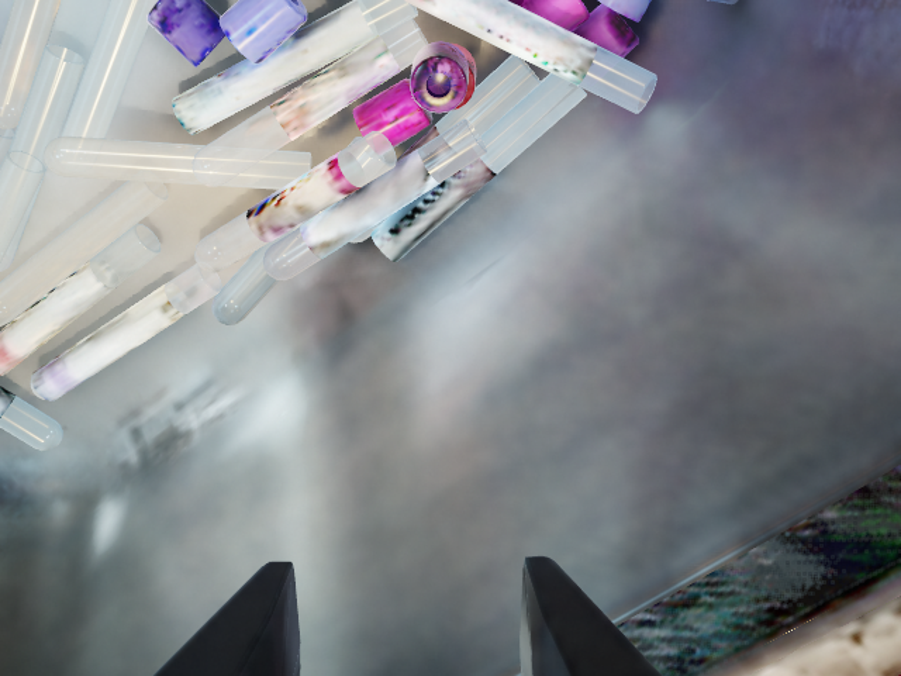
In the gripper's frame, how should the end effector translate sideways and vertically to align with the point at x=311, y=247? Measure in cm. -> It's 3.2 cm left and 3.7 cm down in the gripper's frame.
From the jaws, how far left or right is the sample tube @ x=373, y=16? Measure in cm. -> My estimate is 1.1 cm left.
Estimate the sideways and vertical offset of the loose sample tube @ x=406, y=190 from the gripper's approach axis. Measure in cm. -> Go 0.3 cm left and 1.9 cm down.
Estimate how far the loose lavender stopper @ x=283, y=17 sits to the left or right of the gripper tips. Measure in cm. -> Around 3.5 cm left.
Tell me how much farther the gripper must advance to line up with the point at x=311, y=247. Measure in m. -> Approximately 0.200 m.
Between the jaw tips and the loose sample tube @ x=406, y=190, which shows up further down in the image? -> The jaw tips are further down in the image.
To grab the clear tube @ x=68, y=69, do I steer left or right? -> Easy: left.
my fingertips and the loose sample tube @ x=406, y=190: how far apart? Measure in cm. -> Distance is 20.0 cm.
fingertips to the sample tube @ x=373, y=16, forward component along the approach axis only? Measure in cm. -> About 21.1 cm along the axis.
